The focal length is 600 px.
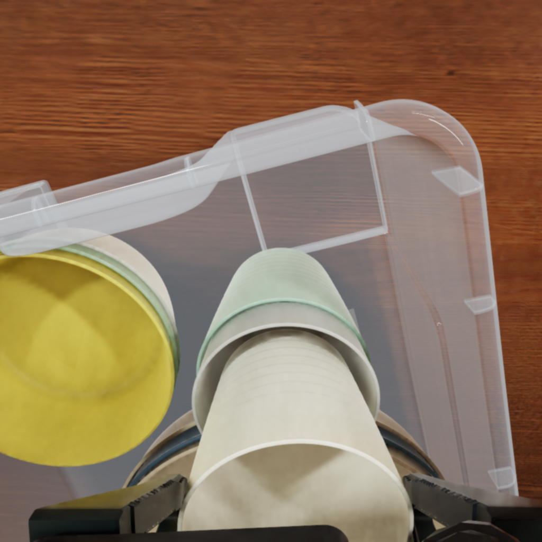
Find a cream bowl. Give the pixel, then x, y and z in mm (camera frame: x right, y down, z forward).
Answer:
[174, 428], at (-53, 87, 331)

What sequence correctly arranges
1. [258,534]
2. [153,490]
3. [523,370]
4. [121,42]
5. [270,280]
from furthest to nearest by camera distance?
[523,370] > [121,42] > [270,280] > [153,490] > [258,534]

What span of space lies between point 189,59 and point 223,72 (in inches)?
0.69

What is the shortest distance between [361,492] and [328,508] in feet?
0.05

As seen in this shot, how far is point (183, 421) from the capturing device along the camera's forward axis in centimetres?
33.2

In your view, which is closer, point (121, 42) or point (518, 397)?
point (121, 42)

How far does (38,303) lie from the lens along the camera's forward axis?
12.50 inches

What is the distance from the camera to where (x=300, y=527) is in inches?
5.15

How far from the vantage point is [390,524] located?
0.21 meters

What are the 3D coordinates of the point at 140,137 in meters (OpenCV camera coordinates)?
(-0.068, -0.070, 0.313)

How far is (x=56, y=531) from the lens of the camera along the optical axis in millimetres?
134

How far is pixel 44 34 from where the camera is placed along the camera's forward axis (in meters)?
0.29

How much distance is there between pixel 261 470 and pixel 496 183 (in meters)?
0.19

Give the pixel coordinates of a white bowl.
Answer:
(144,269)

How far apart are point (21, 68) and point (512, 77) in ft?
0.80

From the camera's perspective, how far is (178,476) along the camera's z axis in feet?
0.65

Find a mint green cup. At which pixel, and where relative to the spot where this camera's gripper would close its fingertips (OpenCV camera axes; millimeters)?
(291, 277), offset (1, -74, 61)

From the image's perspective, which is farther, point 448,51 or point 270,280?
point 448,51

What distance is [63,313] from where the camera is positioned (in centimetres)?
32.0

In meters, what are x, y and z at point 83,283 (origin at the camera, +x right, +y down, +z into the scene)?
(-0.097, 0.007, 0.313)
